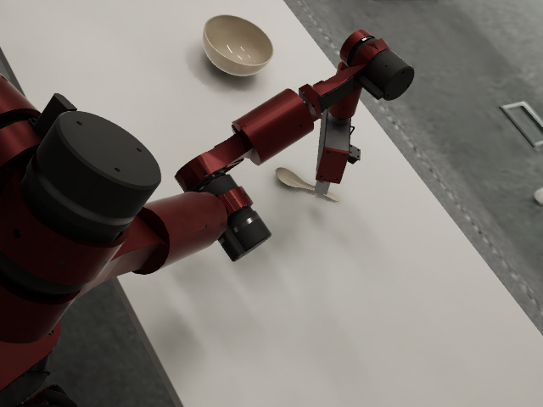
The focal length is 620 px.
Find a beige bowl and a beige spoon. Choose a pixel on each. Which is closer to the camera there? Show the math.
Beige bowl: at (231, 34), depth ≈ 132.9 cm
Beige spoon: at (289, 175), depth ≈ 117.7 cm
Depths: 117.7 < 132.9
Closer: beige spoon
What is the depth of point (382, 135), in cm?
137.2
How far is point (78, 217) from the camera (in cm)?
42.0
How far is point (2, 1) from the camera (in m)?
1.16
